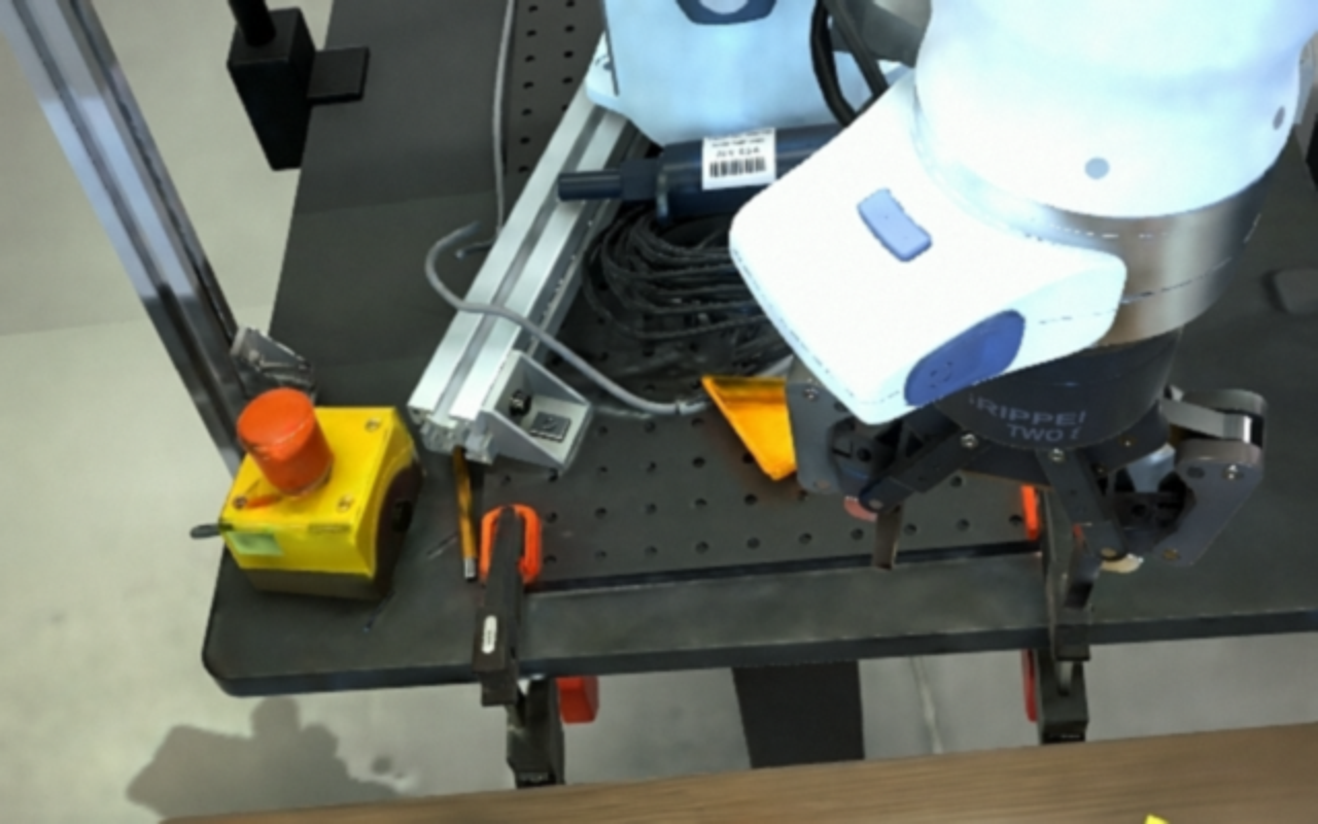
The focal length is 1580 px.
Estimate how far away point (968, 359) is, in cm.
37.0
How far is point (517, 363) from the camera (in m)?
0.817
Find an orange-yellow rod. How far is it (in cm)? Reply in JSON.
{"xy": [460, 468], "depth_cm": 83.5}
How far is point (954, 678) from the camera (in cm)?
150.6
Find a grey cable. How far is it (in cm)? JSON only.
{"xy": [449, 295], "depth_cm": 81.8}
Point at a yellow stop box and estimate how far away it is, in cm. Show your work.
Location: (328, 520)
Opposite edges: (304, 592), (338, 407)
Span in pixels = √((338 − 304)² + (592 − 407)²) = 188 px
Actual span ≈ 9.6 cm
Distance from the camera = focal length × actual span ÷ span in pixels = 1580 × 9.6 ÷ 188 = 80.7 cm
